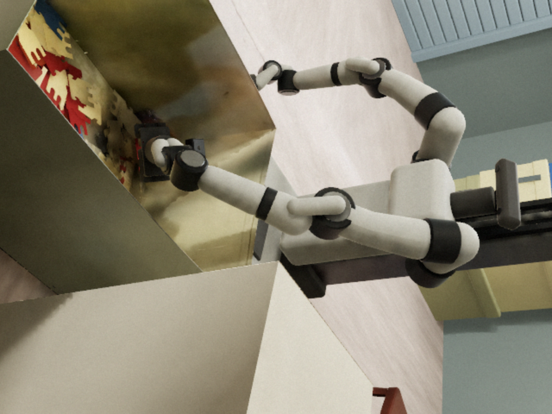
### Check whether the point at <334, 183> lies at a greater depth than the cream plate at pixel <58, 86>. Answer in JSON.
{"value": true}

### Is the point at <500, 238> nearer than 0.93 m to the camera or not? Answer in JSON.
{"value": false}

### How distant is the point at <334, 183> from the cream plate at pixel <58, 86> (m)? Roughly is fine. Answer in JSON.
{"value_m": 1.6}

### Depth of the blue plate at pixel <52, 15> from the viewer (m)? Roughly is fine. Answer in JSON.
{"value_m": 1.3}

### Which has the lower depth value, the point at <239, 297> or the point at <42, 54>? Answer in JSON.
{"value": "point at <239, 297>"}

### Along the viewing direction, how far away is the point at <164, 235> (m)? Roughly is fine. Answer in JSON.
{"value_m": 1.0}

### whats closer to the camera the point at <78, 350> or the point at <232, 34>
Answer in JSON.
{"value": "point at <78, 350>"}

